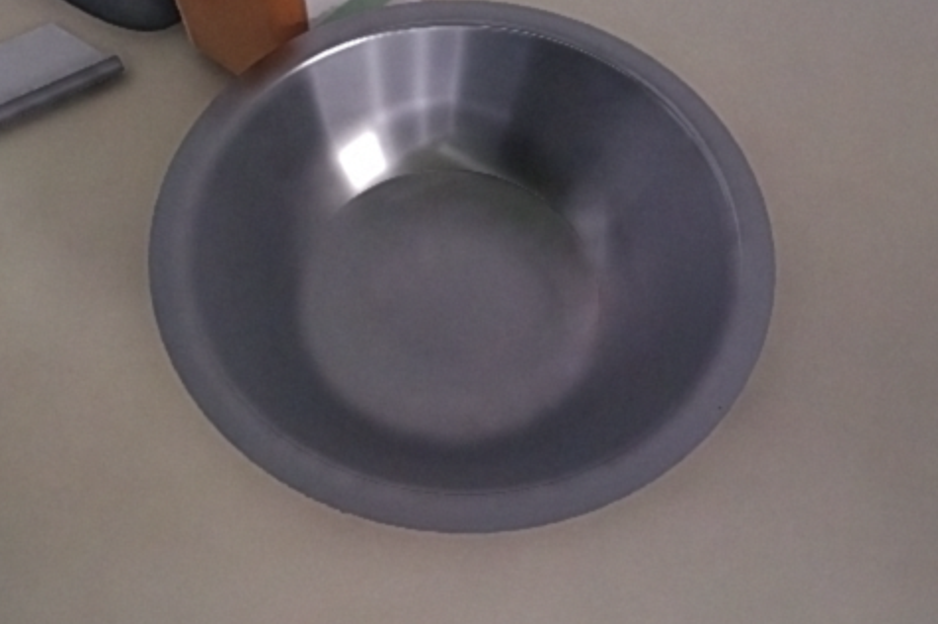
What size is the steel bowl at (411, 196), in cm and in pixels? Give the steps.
Actual size: about 17.0 cm
Edge pixels: (148, 266), (776, 266)
Apparent size = 776 - 148 = 628 px
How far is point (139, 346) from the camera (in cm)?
23.5
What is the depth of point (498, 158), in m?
0.248
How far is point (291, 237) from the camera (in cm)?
23.6
